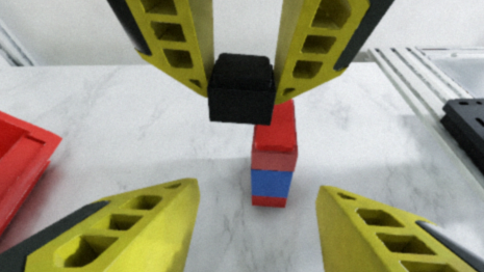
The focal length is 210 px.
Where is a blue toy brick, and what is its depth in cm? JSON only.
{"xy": [265, 184], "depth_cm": 16.8}
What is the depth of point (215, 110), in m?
0.101
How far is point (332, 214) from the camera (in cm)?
7.6
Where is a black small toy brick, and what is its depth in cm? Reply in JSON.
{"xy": [235, 101], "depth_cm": 9.7}
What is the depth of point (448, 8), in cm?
37.1
